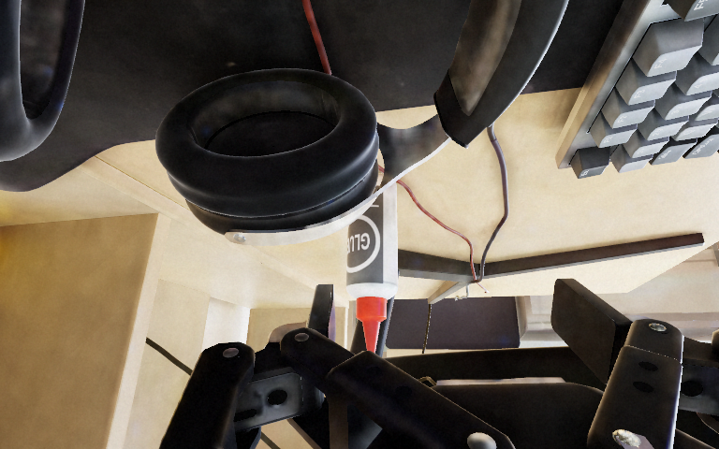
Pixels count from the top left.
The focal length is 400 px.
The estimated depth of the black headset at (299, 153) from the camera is 16.3 cm.
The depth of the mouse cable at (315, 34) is 19.3 cm.
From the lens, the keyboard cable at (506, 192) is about 35.6 cm away.
